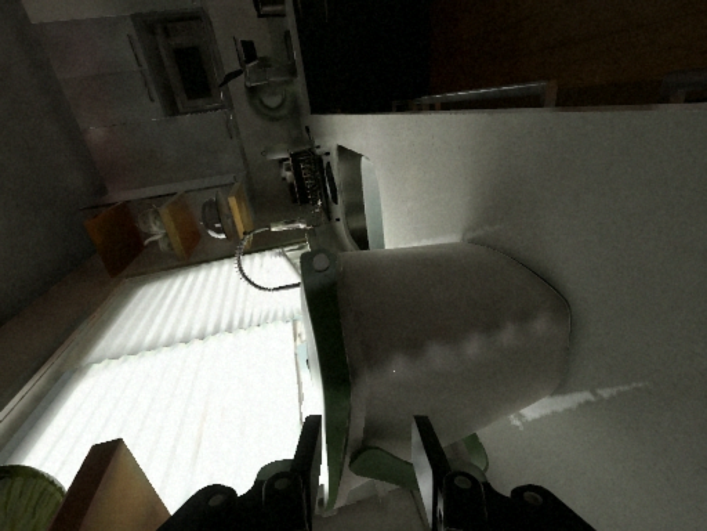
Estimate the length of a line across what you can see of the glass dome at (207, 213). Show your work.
Real size ≈ 20.5 cm
Endpoints: (204, 200), (213, 236)
Apparent size = √((213 − 204)² + (236 − 200)²) = 37 px
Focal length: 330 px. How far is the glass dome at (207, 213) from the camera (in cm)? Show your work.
Depth = focal length × real size / apparent size = 330 × 20.5 / 37 = 182.8 cm
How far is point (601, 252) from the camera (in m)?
0.24
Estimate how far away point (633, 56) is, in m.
1.02
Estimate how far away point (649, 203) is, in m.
0.20
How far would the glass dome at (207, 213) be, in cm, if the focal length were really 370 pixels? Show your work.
Depth = focal length × real size / apparent size = 370 × 20.5 / 37 = 205.0 cm
